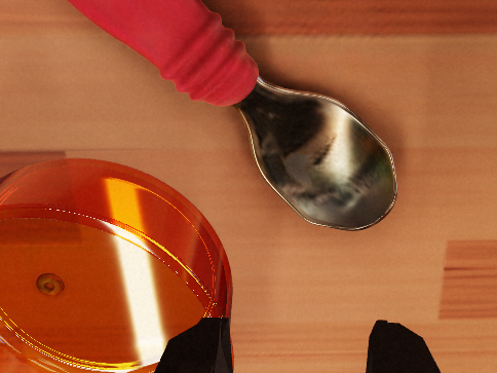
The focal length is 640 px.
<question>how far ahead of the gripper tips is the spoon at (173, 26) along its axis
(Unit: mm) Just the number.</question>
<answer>43</answer>
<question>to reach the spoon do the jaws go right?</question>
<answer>No</answer>
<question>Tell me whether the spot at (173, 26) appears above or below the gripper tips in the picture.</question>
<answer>Above</answer>
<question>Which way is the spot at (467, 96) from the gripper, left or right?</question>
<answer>right</answer>
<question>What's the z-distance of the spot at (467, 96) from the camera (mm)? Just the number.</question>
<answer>169</answer>
